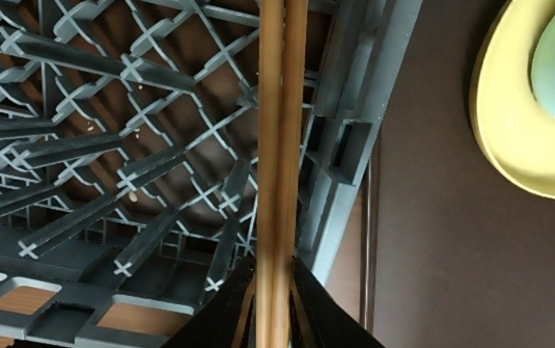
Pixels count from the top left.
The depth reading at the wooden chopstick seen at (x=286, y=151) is 8.6 cm.
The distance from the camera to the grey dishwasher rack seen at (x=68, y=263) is 18.0 cm.
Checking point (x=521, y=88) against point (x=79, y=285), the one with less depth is point (x=79, y=285).
